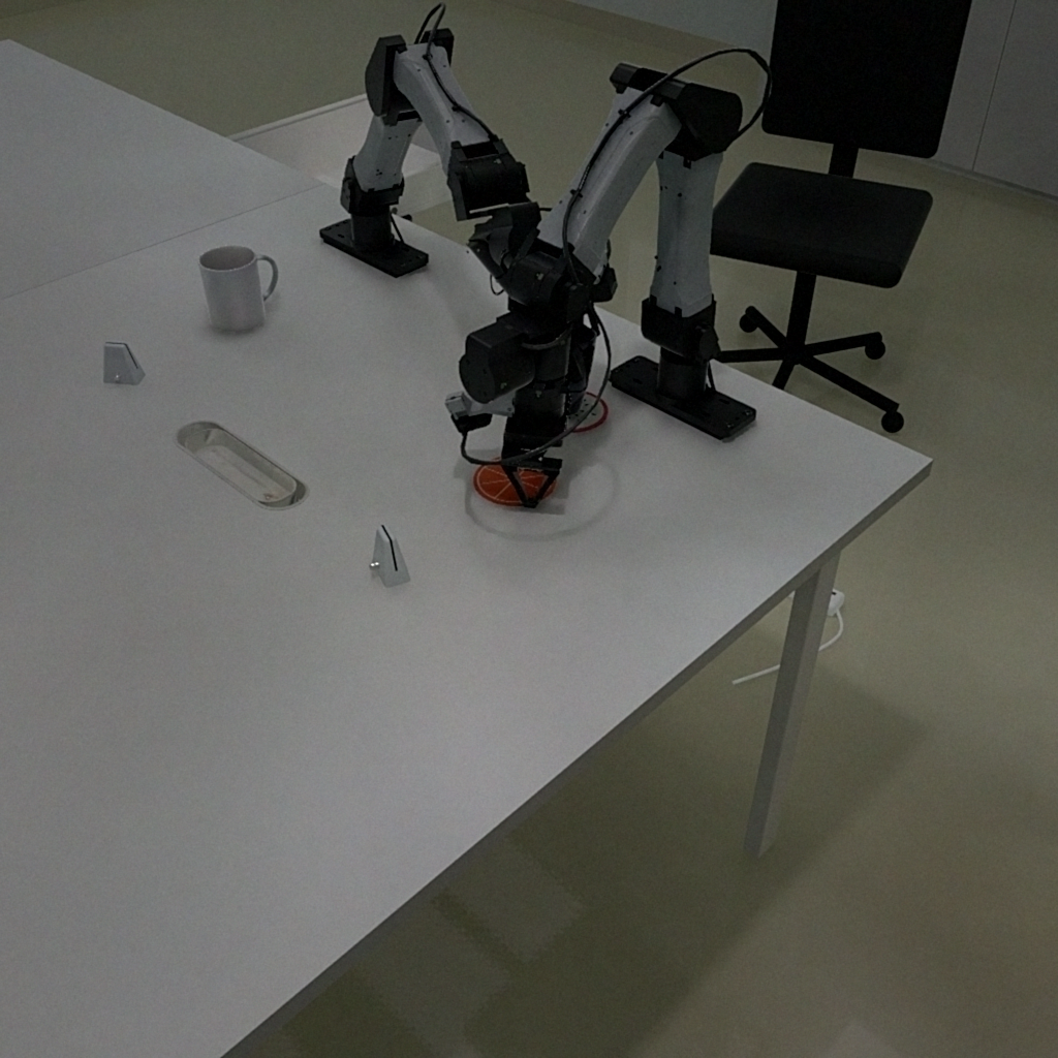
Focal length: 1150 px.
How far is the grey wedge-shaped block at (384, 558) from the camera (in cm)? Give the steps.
Actual size ~ 5.7 cm
Endpoints: (376, 535), (395, 585)
Apparent size = sqrt((395 - 376)**2 + (585 - 535)**2) = 53 px
Depth = focal length * actual size / apparent size = 1150 * 5.7 / 53 = 123.7 cm
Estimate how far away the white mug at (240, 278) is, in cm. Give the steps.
Actual size ~ 12.2 cm
Endpoints: (233, 245), (251, 328)
Apparent size = sqrt((251 - 233)**2 + (328 - 245)**2) = 85 px
Depth = focal length * actual size / apparent size = 1150 * 12.2 / 85 = 165.1 cm
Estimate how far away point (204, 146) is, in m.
2.182
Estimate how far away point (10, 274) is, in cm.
177.3
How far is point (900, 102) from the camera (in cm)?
261.8
